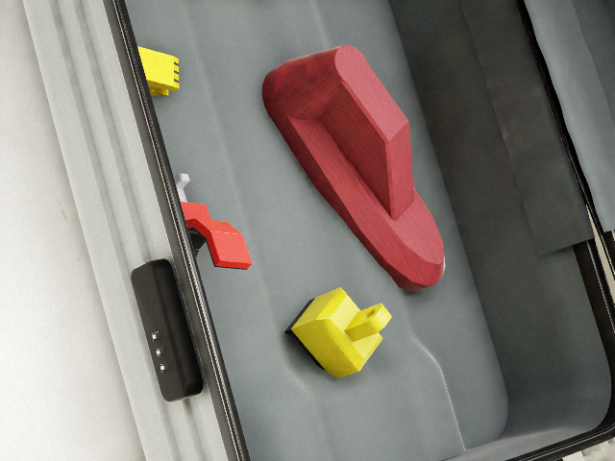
**Question:** Which is the more faraway one, the point at (158, 264) or the point at (501, 81)? Reply in plain English.
**Answer:** Of the point at (158, 264) and the point at (501, 81), the one with the larger depth is the point at (501, 81).

**Question:** How far is the point at (524, 339) from where the picture was taken? Reply in plain English.
**Answer:** In camera coordinates, the point at (524, 339) has a depth of 108.5 centimeters.

**Question:** Work out how much farther the point at (460, 232) lies from the camera than the point at (106, 206) does. Reply in plain English.
**Answer:** The distance from the camera to the point at (460, 232) exceeds that to the point at (106, 206) by 23.2 centimeters.

**Question:** In terms of depth, which comes first from the camera: the point at (523, 451) or the point at (184, 399)? Reply in plain English.
**Answer:** Weighing the point at (523, 451) against the point at (184, 399) for camera distance, the nearer is the point at (184, 399).

